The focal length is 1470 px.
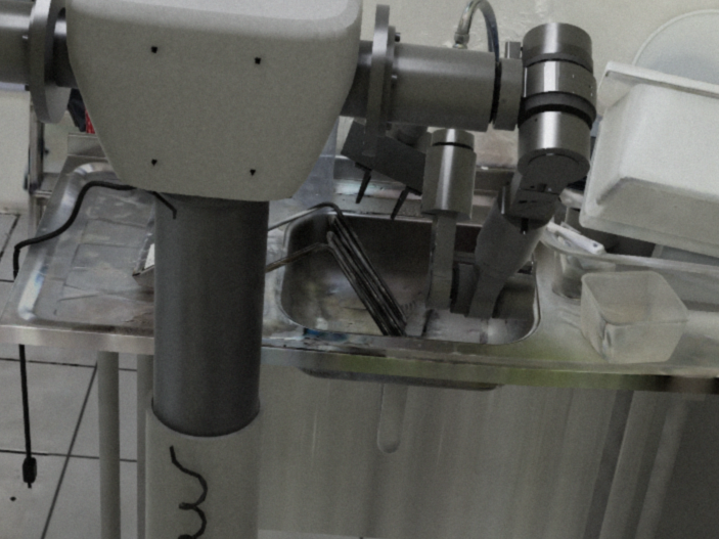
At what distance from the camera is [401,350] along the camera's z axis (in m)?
2.178

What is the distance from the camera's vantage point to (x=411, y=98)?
1.684m

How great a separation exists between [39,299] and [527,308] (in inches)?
28.85

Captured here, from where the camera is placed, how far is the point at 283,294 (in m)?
2.328

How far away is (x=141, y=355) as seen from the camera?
2.708 meters

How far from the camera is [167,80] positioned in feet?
5.338

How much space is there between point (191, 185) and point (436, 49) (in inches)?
12.62

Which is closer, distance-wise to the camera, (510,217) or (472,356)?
(510,217)

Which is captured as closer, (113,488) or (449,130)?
(449,130)

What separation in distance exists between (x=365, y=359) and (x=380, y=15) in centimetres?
64.4

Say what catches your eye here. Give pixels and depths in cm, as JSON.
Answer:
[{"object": "translucent plastic tub", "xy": [682, 241], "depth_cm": 226.2}, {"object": "metal tap", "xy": [490, 15], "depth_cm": 233.1}, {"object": "metal heating element", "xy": [370, 277], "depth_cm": 238.5}, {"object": "translucent plastic box", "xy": [622, 330], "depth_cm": 212.2}, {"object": "black cord", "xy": [73, 217], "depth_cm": 231.4}]

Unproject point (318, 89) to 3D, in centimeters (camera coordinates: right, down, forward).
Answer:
(-4.5, -19.8, 163.2)

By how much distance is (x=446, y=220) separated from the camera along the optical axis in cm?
203.5

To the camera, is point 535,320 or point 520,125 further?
point 535,320

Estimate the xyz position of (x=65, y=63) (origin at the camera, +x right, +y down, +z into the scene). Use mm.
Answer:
(-328, -230, 1684)

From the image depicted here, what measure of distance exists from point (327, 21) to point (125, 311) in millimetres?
764

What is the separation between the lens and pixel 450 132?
2.054m

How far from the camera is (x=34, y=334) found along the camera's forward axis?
2.155 m
